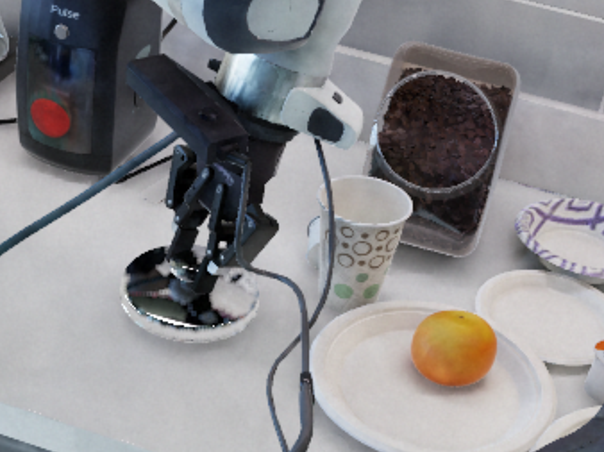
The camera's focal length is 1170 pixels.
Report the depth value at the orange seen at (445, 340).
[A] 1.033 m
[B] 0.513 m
A
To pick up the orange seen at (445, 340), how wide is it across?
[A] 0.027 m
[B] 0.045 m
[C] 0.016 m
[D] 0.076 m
D
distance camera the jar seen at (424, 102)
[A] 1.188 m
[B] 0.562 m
A
